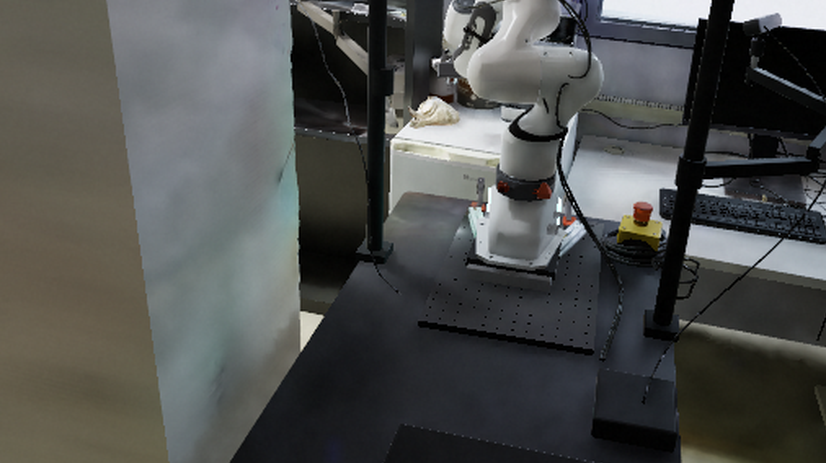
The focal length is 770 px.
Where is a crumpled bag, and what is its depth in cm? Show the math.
Pixel: (433, 106)
Opposite edges: (409, 114), (453, 109)
Size in the image = √((453 - 409)² + (114 - 109)²) = 44 px
True size ≈ 13.7 cm
Distance from the camera = focal length · true size / size in the image = 770 · 13.7 / 44 = 239.8 cm
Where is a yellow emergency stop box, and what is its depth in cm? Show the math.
Pixel: (648, 233)
Opposite edges: (635, 245), (649, 204)
Size in the image = √((649 - 635)² + (245 - 204)²) = 43 px
True size ≈ 9.0 cm
Distance from the camera = focal length · true size / size in the image = 770 · 9.0 / 43 = 161.2 cm
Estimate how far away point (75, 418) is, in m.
1.232
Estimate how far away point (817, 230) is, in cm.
211.6
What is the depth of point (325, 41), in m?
2.767
